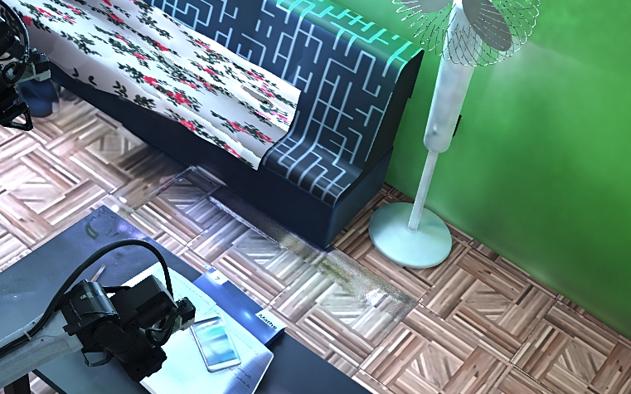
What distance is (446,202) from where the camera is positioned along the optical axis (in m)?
2.845

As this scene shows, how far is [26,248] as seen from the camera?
2.561 metres

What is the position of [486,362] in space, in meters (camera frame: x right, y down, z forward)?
(0.480, 0.463, 2.534)

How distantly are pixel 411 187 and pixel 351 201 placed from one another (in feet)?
0.973

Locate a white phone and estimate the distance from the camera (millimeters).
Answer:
(211, 338), 1876 millimeters

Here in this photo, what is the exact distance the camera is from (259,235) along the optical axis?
8.940ft

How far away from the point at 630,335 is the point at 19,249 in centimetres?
178.8

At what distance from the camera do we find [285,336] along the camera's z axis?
1.961m

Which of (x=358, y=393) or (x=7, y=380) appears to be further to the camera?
(x=358, y=393)

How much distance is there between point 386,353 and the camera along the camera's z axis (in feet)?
8.208

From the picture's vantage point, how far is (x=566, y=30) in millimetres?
2260

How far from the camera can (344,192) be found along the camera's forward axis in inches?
102.68

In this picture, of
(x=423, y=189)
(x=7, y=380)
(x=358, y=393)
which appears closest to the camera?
(x=7, y=380)

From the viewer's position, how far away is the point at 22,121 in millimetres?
2903

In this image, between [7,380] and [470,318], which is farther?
[470,318]

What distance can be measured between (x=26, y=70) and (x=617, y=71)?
1.402 meters

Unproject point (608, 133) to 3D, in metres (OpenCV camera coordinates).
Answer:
(0.767, -0.167, 2.344)

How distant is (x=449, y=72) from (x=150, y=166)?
1044 millimetres
